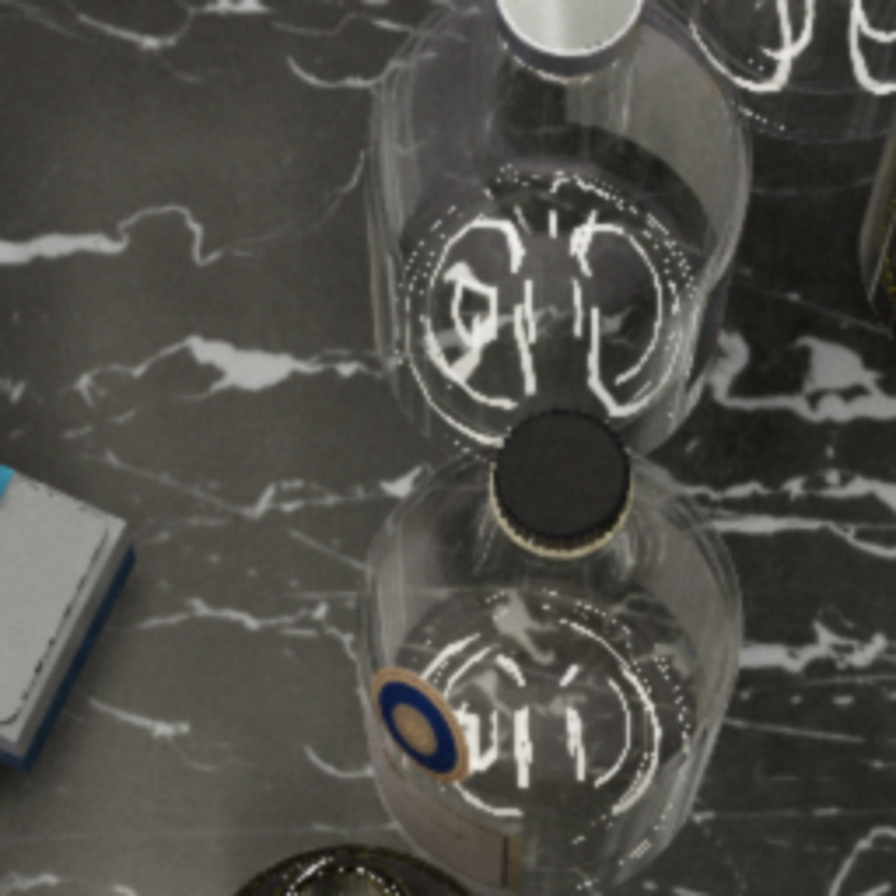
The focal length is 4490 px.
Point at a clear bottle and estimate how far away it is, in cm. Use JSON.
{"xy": [596, 743], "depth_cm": 101.6}
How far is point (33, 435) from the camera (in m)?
1.191
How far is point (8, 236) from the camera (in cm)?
120.3
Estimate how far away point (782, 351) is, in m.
1.197
